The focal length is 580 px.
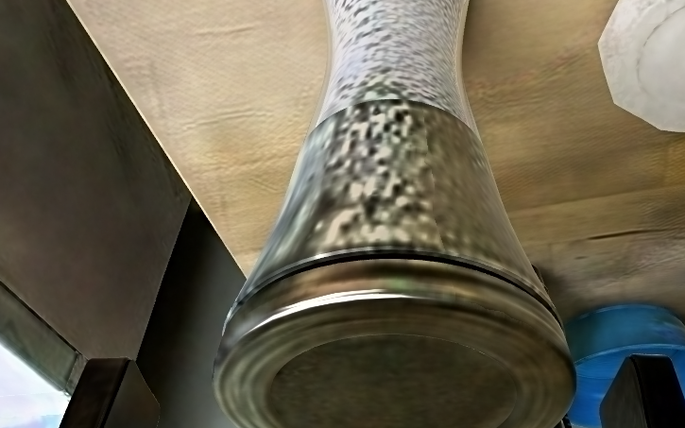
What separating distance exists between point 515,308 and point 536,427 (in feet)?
0.116

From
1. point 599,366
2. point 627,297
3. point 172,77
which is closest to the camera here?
point 172,77

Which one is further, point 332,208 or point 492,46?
point 492,46

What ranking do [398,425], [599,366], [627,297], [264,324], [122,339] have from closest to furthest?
[264,324] → [398,425] → [627,297] → [599,366] → [122,339]

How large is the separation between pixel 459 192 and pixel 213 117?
0.701 feet

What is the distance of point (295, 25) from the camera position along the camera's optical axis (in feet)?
0.842

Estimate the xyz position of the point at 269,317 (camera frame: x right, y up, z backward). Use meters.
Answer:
(-0.011, -0.015, -0.087)

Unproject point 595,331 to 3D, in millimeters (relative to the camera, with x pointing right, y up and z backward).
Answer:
(166, -77, -373)

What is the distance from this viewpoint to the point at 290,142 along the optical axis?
0.304 meters

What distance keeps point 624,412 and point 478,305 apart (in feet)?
0.133

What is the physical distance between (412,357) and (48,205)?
50.6cm

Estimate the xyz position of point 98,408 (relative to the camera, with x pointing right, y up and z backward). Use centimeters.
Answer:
(-3.8, -3.0, -9.5)

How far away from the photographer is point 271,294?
0.297 feet

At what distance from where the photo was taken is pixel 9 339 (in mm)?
456

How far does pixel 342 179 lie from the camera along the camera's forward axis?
109mm

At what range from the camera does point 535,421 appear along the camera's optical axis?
0.345 ft

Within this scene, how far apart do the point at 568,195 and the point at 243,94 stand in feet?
0.598

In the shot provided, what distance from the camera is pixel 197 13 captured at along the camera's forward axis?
0.842ft

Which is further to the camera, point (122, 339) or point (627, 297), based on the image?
point (122, 339)

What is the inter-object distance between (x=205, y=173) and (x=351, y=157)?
223 mm

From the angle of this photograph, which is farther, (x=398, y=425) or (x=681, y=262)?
(x=681, y=262)

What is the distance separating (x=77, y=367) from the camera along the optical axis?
0.520 meters

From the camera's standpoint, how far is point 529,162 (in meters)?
0.302
